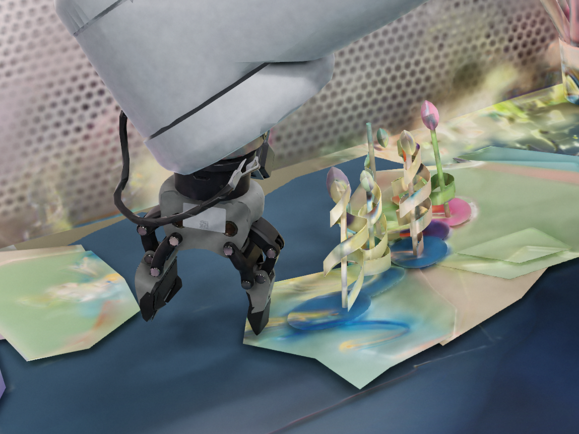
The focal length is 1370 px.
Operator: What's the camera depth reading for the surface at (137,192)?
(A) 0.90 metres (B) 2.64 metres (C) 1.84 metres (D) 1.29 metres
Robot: D
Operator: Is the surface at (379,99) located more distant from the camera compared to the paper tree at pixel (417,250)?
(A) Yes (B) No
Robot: A
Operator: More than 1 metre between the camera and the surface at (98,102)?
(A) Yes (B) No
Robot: A
